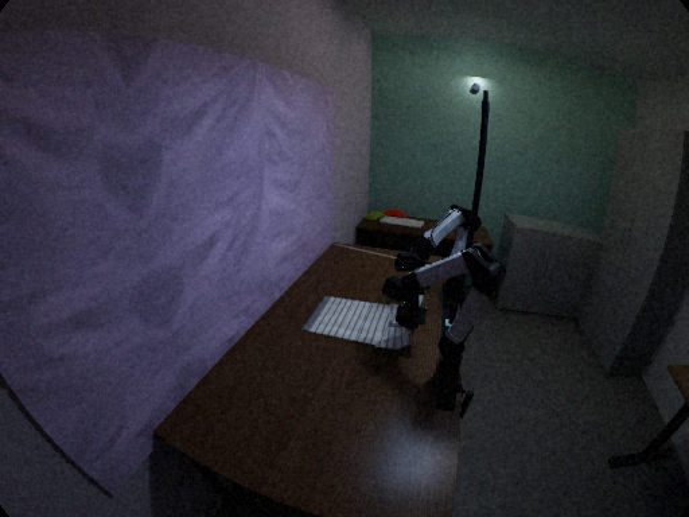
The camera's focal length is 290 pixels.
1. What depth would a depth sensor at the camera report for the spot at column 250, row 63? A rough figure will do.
Approximately 84 cm
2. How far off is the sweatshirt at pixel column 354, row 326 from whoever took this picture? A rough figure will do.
Approximately 115 cm
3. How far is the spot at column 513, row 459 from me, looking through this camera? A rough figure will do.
Approximately 114 cm
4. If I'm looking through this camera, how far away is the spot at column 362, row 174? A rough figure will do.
Approximately 258 cm
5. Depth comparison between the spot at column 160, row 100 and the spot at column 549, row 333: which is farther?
The spot at column 549, row 333
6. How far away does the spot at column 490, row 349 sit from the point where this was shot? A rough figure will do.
Approximately 201 cm
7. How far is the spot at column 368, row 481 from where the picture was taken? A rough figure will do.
Approximately 57 cm
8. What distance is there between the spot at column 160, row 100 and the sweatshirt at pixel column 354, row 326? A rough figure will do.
Approximately 103 cm
